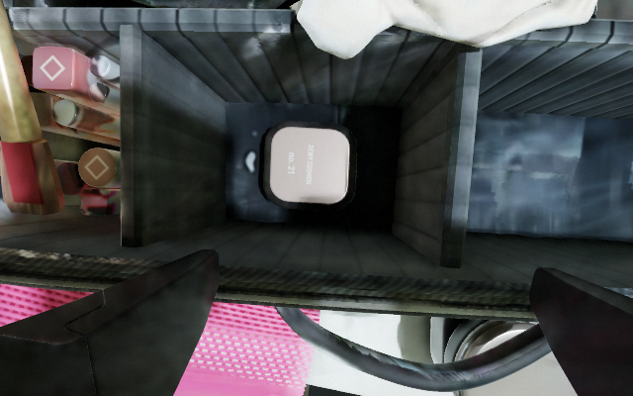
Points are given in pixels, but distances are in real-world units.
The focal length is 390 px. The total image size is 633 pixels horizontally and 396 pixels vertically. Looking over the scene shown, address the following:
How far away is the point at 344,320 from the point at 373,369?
110mm

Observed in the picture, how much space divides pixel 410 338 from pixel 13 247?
0.250m

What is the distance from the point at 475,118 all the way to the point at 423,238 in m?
0.062

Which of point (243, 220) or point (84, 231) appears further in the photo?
point (243, 220)

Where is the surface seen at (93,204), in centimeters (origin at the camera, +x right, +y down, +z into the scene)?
(-10.7, 0.3, 18.8)

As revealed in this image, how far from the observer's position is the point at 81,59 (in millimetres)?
178

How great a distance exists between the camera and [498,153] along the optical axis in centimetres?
28.1

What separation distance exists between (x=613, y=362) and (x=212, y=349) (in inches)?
10.19

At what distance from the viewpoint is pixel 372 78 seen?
218 mm

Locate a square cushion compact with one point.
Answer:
(326, 169)

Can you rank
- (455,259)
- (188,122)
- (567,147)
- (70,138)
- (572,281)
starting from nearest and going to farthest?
(572,281) < (455,259) < (188,122) < (70,138) < (567,147)

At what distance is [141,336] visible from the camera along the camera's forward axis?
7.2cm

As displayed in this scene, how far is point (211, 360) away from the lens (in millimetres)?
288

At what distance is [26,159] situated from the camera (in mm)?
167

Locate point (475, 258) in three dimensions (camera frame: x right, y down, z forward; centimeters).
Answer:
(7.2, 2.8, 17.9)

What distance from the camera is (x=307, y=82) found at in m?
0.232

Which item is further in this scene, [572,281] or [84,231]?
[84,231]

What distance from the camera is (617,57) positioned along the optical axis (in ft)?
0.557
